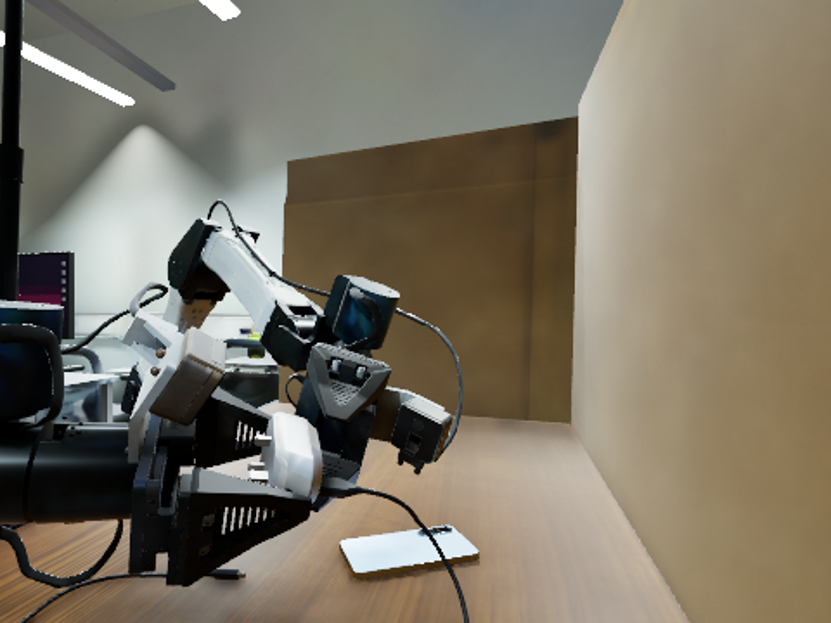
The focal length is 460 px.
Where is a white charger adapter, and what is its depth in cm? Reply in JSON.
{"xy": [284, 456], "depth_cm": 28.8}
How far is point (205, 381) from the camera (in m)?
0.245
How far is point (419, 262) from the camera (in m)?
1.245
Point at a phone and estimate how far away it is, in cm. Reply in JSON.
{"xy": [378, 549], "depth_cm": 51.4}
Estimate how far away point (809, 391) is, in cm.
26.6
